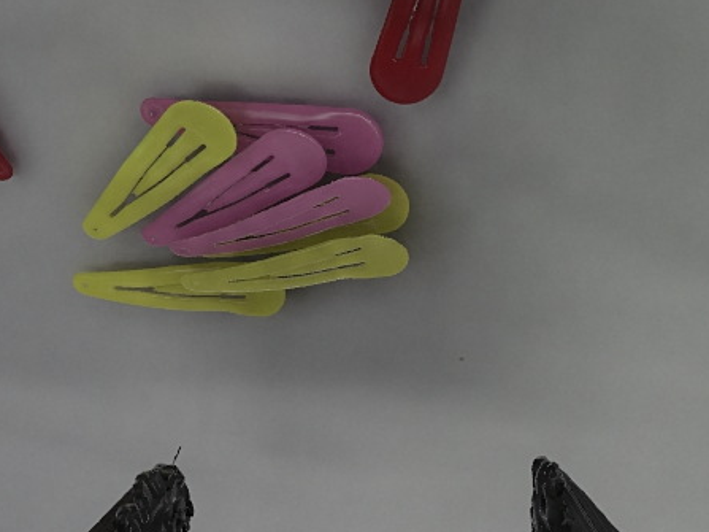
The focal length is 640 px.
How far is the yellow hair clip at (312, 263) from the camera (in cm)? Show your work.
Actual size ≈ 4.4 cm
Edges: (181, 280), (407, 251)
Size in pixels = √((407 - 181)² + (280 - 251)²) = 228 px
Distance from the camera = focal length × actual size / size in pixels = 640 × 4.4 / 228 = 12.4 cm
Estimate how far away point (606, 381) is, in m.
0.148
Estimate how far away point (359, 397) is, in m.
0.150
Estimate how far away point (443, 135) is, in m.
0.121
